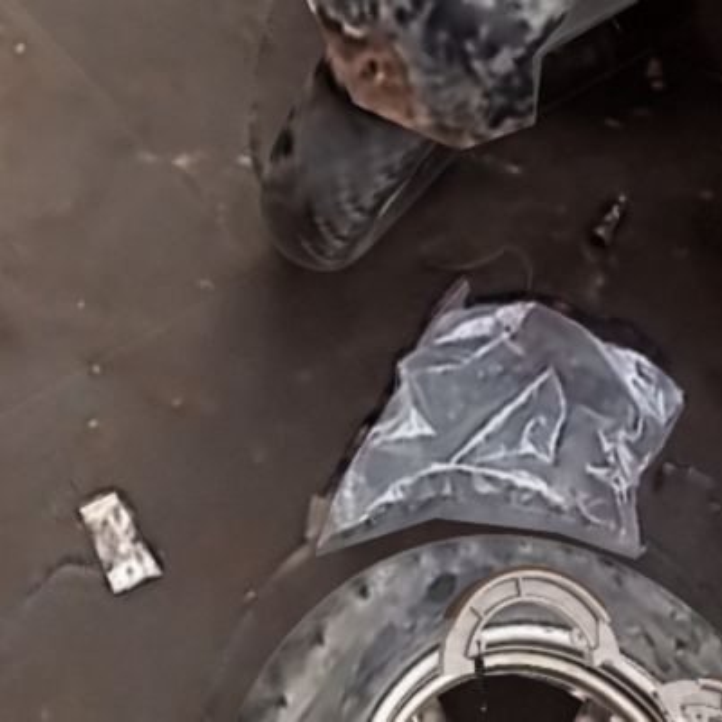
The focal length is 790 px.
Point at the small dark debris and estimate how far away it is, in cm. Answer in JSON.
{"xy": [603, 231], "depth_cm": 84.8}
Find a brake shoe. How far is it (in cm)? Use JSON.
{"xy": [472, 609], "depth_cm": 50.9}
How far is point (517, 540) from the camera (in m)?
0.57
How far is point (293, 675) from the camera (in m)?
0.47
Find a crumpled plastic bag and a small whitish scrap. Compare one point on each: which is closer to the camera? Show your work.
Crumpled plastic bag: pixel (536, 394), depth: about 70.2 cm
Small whitish scrap: pixel (136, 562), depth: about 60.2 cm
Comparison: 60.2 < 70.2
Closer: small whitish scrap
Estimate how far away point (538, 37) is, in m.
0.41
